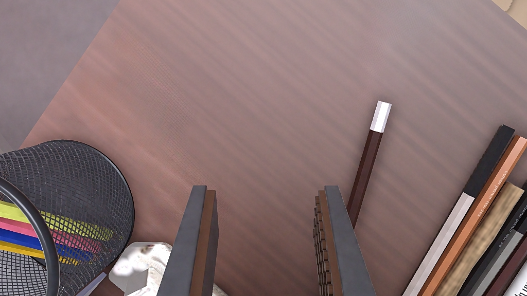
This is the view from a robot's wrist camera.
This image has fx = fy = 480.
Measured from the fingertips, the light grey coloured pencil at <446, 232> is 14.4 centimetres away.
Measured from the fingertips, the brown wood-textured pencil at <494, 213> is 15.5 centimetres away.
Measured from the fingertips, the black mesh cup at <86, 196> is 17.6 centimetres away.
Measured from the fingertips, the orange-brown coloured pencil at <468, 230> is 15.1 centimetres away.
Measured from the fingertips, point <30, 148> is 17.1 centimetres away.
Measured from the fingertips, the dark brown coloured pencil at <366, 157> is 11.7 centimetres away.
